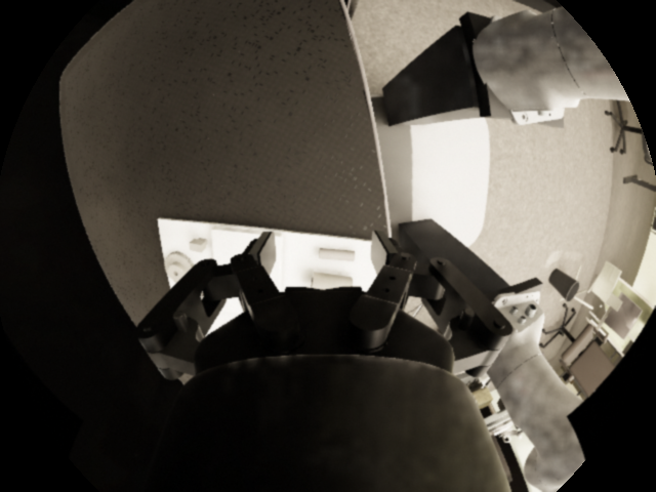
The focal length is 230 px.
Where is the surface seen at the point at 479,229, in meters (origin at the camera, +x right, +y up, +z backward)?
(0.662, 0.074, -0.862)

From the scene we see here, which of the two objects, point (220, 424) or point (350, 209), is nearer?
point (220, 424)

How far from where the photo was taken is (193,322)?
7.7cm

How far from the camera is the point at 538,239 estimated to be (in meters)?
1.21

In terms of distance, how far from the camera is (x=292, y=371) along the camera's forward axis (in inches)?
1.08

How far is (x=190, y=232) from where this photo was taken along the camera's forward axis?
315 millimetres

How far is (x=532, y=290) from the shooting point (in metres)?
0.36

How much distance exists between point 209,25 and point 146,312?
0.56 meters

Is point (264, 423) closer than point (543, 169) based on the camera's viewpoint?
Yes

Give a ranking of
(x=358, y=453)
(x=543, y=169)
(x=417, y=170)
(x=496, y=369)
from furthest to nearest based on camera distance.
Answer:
(x=543, y=169) > (x=417, y=170) > (x=496, y=369) > (x=358, y=453)

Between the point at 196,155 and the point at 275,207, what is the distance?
14.2cm

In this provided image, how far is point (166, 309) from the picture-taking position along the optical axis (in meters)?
0.07

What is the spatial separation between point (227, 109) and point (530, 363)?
0.60 meters

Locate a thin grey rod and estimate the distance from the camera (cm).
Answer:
[323, 253], 31.7 cm

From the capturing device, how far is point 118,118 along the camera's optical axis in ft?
0.76

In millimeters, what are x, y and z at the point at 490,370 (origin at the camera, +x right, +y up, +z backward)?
(302, -231, -311)

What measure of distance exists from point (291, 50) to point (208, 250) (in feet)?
1.03

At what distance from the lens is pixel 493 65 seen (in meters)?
0.18
